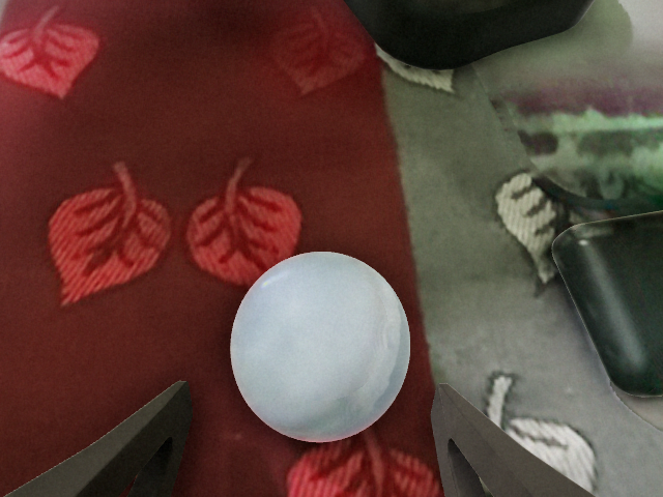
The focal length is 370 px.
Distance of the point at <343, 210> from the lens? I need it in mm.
161 mm.
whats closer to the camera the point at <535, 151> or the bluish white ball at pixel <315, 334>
The bluish white ball at pixel <315, 334>.
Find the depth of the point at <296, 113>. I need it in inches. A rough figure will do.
7 in.
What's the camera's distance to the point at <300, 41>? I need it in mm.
199 mm.
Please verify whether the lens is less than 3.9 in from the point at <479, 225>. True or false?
False.
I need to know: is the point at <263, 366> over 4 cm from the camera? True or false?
True.
